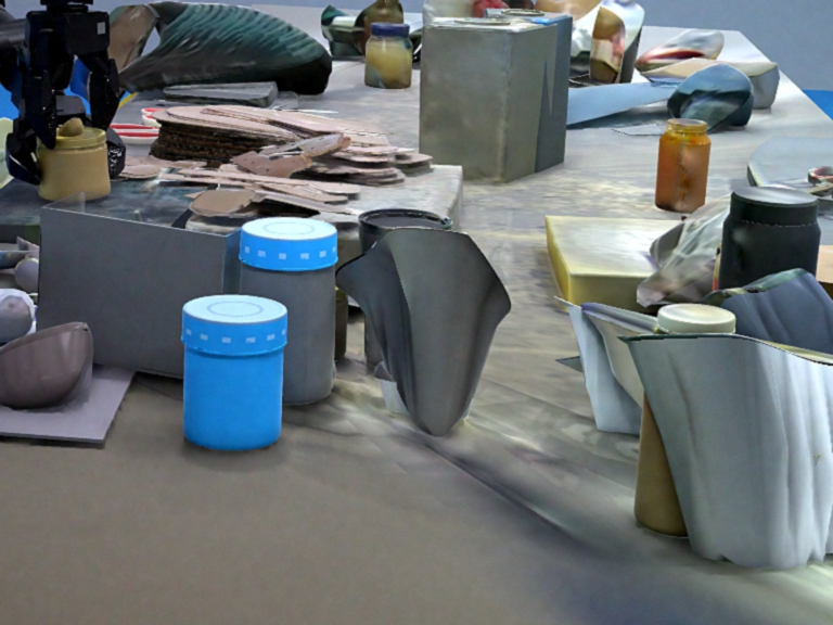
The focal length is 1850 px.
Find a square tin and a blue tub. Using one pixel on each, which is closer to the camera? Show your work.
Square tin: at (456, 118), depth: about 265.1 cm
Blue tub: at (236, 398), depth: about 152.6 cm
Comparison: 152.6 < 265.1
Answer: blue tub
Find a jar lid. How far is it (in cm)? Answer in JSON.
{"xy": [66, 132], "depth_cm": 224.0}
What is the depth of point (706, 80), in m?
3.25
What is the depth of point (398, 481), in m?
1.50
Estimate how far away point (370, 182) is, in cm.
241.2
